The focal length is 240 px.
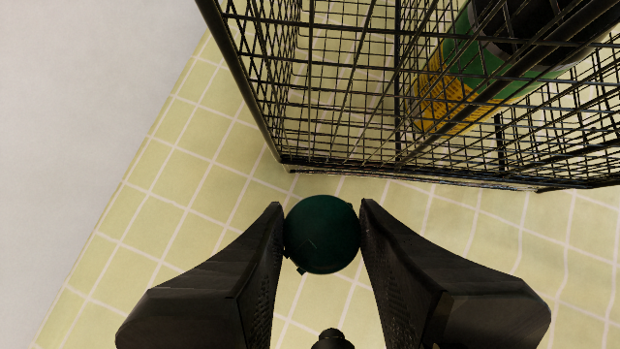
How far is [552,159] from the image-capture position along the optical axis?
0.437ft

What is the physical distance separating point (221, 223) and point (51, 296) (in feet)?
0.477

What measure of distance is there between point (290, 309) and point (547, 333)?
0.205 m

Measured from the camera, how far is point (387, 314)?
0.259ft

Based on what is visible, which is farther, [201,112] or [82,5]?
[201,112]

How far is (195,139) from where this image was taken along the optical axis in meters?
0.228

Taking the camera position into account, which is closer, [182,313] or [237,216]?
[182,313]

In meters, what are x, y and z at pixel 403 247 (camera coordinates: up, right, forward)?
(-0.022, 0.028, 0.072)

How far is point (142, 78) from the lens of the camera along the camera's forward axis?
205 millimetres

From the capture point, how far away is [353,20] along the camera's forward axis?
10.11 inches

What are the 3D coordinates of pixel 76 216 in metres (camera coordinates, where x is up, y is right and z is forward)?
(-0.034, -0.187, 0.191)

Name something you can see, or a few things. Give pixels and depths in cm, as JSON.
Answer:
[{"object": "black wire rack", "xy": [214, 10], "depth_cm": 5.3}]

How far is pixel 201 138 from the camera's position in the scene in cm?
22.8

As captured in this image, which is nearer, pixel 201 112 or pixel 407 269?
pixel 407 269

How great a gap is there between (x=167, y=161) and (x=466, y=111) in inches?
9.21

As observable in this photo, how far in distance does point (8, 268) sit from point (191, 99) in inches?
7.00

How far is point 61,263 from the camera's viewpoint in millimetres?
193

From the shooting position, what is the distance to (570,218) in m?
0.209
